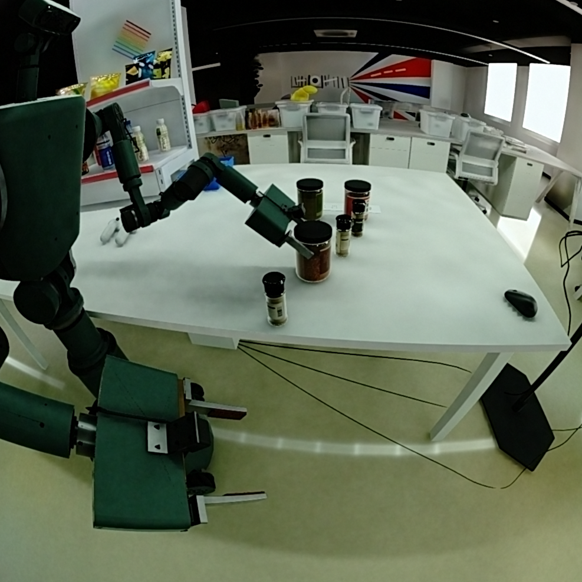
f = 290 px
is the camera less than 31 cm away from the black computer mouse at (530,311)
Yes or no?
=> No.
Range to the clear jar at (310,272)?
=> Roughly 65.5 cm.
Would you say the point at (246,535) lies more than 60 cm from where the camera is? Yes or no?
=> Yes.
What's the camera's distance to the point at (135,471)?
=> Roughly 16.9 cm.
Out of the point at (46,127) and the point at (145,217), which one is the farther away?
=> The point at (145,217).
